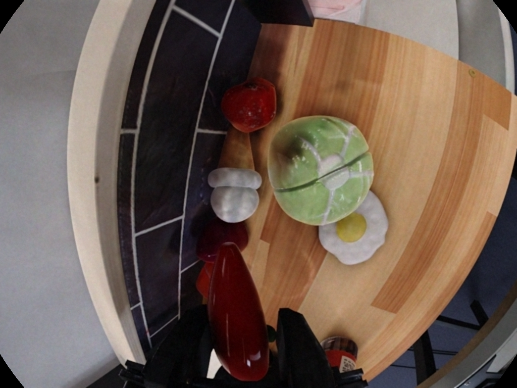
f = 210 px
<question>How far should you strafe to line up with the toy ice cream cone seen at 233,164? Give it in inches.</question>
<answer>0.4 in to the left.</answer>
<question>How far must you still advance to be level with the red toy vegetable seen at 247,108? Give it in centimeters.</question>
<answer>5.7 cm.</answer>
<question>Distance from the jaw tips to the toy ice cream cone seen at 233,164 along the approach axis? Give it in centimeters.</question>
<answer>6.9 cm.</answer>
